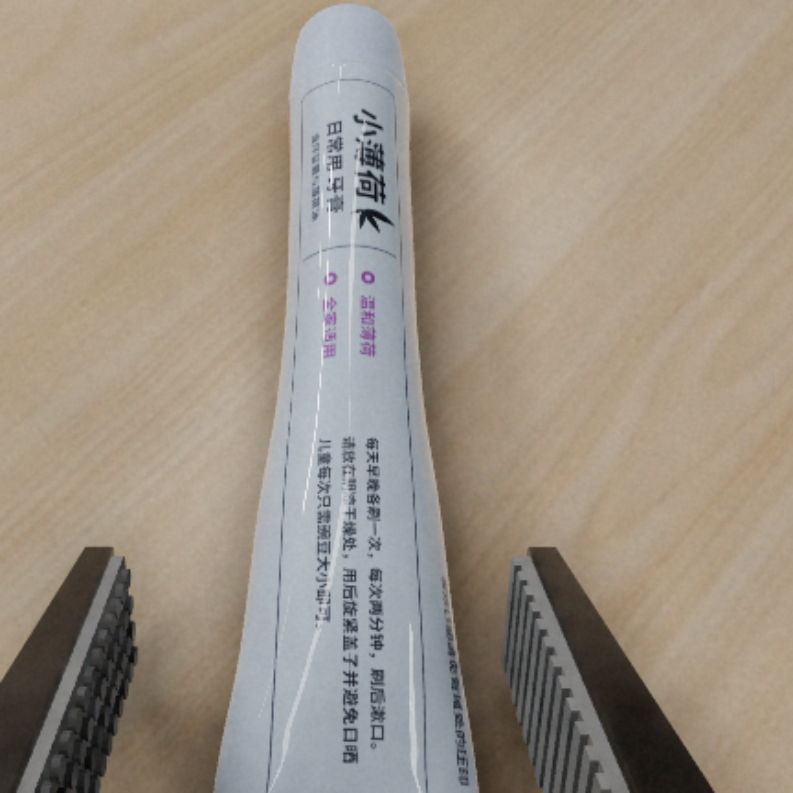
How far in the gripper's pointing direction does the point at (175, 279) lie beyond the fingertips?
70 mm
Homework: in the wrist camera image, how far above or below the gripper axis is the point at (782, 166)?
up: 60 mm
Does the point at (175, 279) lie on the left-hand or right-hand side of the gripper?
left
